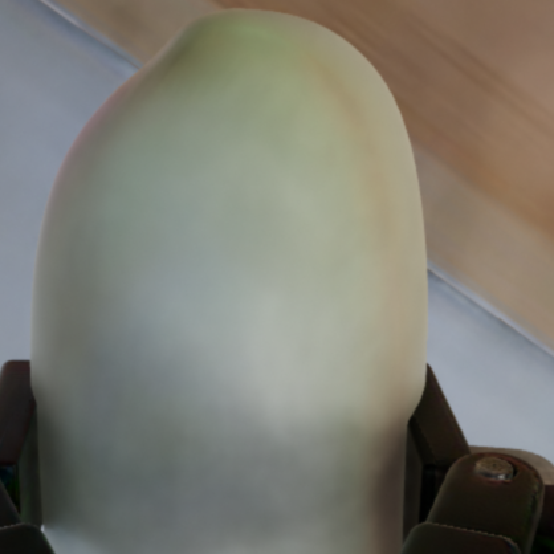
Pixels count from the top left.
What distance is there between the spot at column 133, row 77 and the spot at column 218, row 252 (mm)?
Best guess: 36 mm.
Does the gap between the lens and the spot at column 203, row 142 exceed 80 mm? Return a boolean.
true
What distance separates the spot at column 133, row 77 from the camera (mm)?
173 mm.
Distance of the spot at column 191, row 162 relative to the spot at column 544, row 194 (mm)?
They're about 155 mm apart.
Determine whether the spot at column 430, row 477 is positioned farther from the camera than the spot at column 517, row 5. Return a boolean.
false
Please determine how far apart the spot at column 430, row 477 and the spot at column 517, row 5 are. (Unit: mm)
Roughly 154 mm in a straight line.
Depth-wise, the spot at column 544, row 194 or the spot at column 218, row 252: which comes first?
Going with the spot at column 218, row 252.
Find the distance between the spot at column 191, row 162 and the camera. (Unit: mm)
Around 154 mm.
